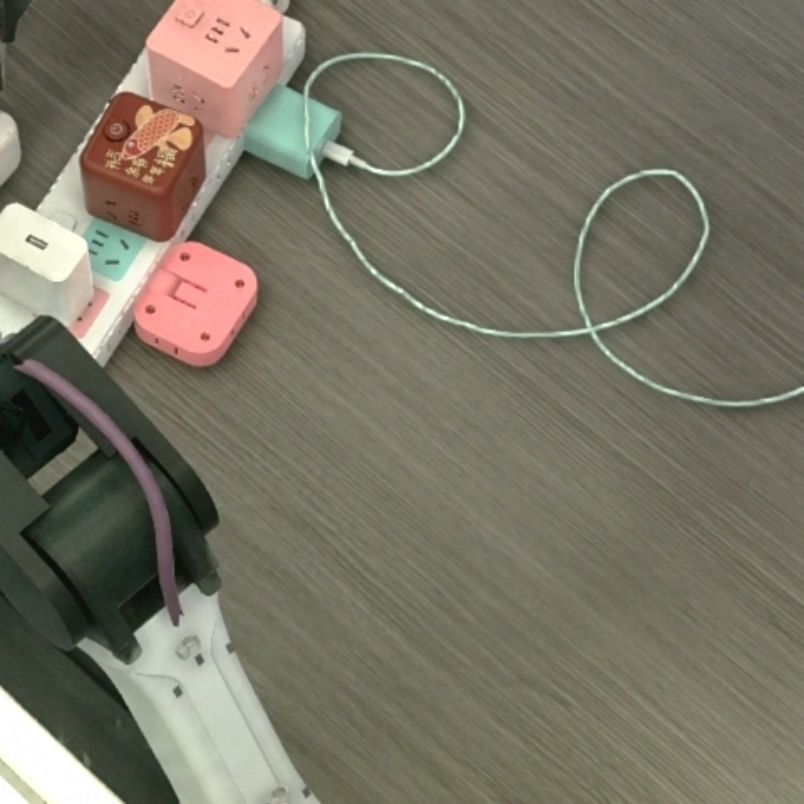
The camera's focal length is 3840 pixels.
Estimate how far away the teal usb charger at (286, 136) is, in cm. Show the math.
Real size ≈ 3.9 cm
Opposite edges: (273, 163), (303, 103)
Size in pixels = √((303 - 273)² + (163 - 103)²) = 67 px
Distance = focal length × real size / size in pixels = 3840 × 3.9 / 67 = 223.5 cm
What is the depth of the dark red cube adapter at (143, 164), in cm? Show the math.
Real size ≈ 7.5 cm
Opposite edges: (118, 225), (167, 107)
Size in pixels = √((167 - 118)² + (225 - 107)²) = 128 px
Distance = focal length × real size / size in pixels = 3840 × 7.5 / 128 = 225.0 cm
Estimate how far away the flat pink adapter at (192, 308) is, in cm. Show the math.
Real size ≈ 6.7 cm
Opposite edges: (165, 351), (225, 256)
Size in pixels = √((225 - 165)² + (351 - 256)²) = 112 px
Distance = focal length × real size / size in pixels = 3840 × 6.7 / 112 = 229.7 cm
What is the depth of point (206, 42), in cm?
218.3
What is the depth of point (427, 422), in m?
2.17
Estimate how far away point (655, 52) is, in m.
2.27
